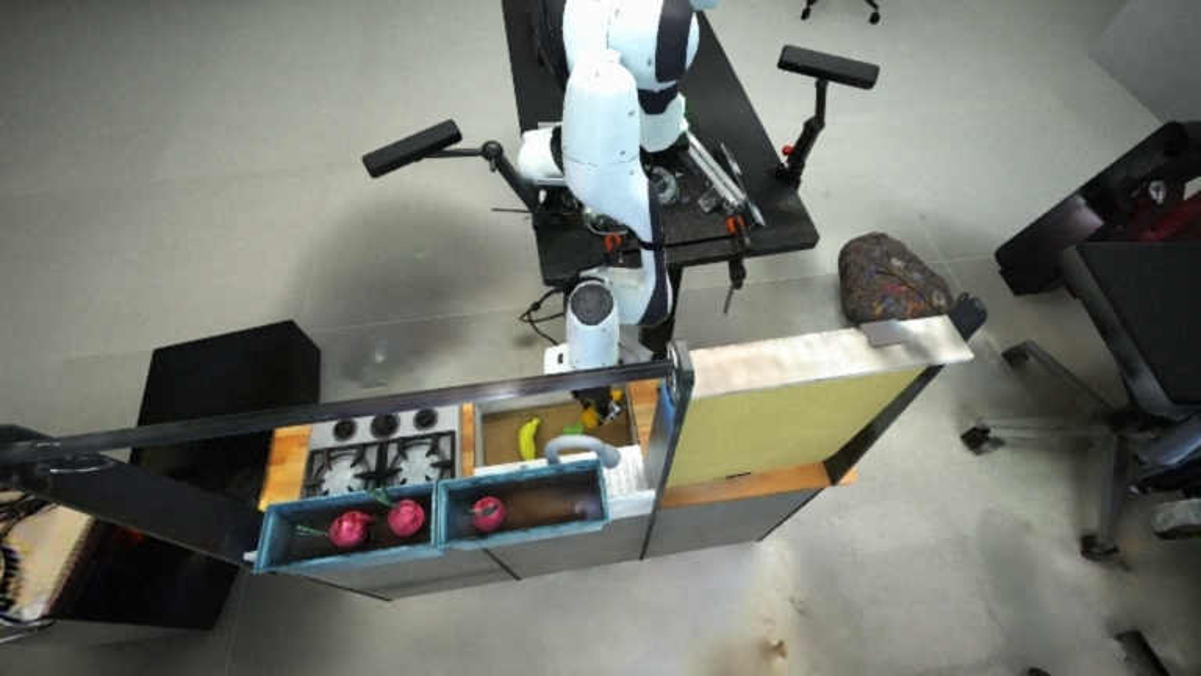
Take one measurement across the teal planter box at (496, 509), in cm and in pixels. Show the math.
True span ≈ 26.3 cm
Edges: (437, 518), (606, 493)
Apparent span = √((606 - 437)² + (518 - 493)²) = 171 px
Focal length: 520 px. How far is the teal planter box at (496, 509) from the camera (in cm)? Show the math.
Distance = focal length · true span / apparent span = 520 · 26.3 / 171 = 80.0 cm
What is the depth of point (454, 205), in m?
2.185
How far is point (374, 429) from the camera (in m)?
1.023
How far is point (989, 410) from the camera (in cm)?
166.4
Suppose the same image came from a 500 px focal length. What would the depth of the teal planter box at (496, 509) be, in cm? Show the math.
Distance = focal length · true span / apparent span = 500 · 26.3 / 171 = 76.9 cm
